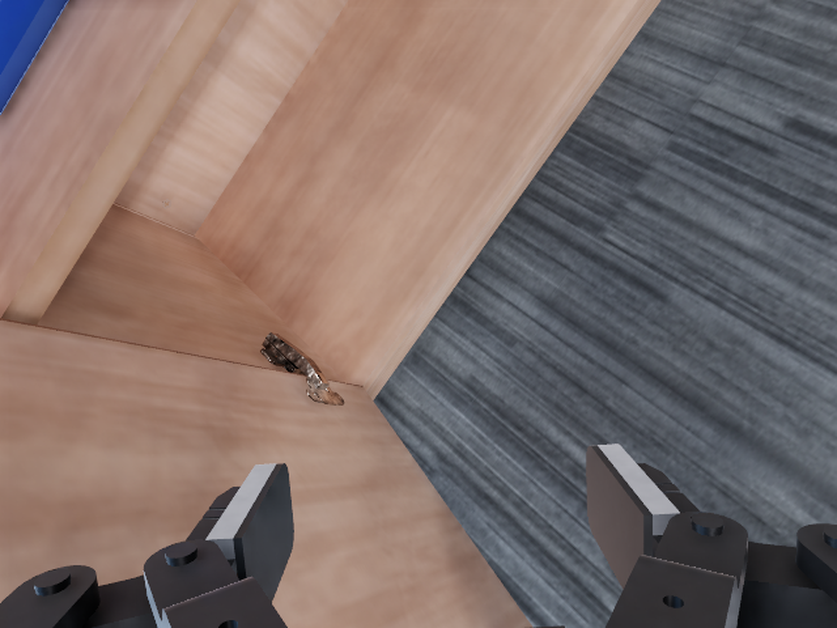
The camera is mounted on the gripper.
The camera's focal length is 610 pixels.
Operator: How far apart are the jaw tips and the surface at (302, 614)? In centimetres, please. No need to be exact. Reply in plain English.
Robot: Measured at the fingertips, my distance to the surface at (302, 614) is 29 cm.
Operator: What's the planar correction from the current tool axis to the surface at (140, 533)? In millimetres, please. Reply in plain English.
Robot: To center the surface at (140, 533) on the tool axis, the gripper moves 160 mm left and 109 mm down.
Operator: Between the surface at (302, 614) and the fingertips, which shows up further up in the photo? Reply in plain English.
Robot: The fingertips are further up in the photo.
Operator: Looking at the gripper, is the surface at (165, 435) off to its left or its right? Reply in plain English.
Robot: Measured against the claw, the surface at (165, 435) lies left.
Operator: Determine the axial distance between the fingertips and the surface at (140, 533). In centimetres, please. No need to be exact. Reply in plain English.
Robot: The along-axis distance from the fingertips to the surface at (140, 533) works out to 18 cm.
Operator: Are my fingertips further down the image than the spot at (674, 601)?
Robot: No.
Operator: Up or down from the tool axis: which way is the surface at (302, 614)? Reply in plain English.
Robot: In the gripper's frame, the vertical direction toward the surface at (302, 614) is down.
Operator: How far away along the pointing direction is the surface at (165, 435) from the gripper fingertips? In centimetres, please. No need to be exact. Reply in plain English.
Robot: Looking down the gripper's axis, the fingertips are behind the surface at (165, 435) by 26 cm.
